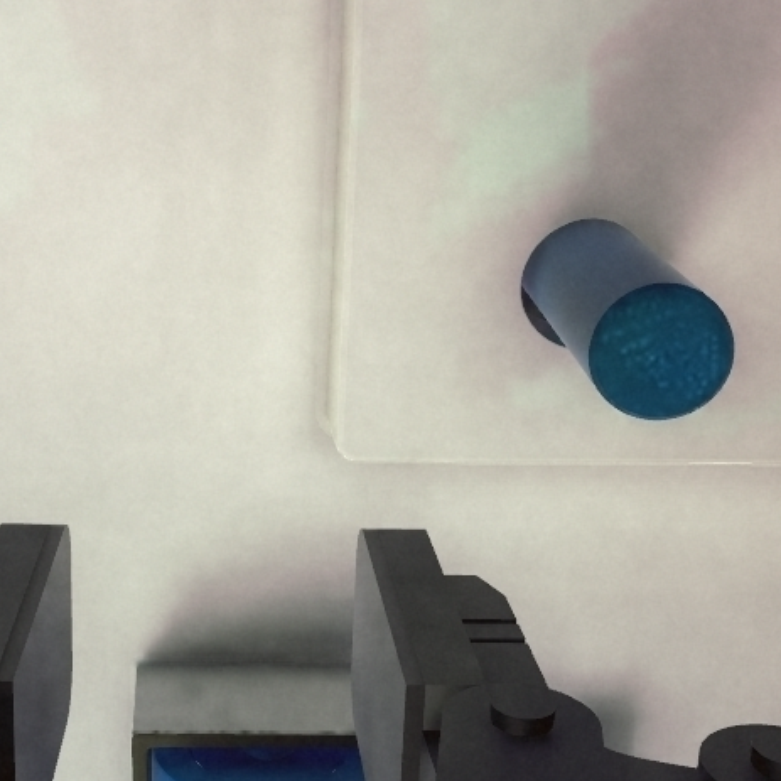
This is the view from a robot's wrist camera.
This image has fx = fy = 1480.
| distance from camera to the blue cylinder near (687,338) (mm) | 159 |
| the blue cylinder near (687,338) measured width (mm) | 15 |
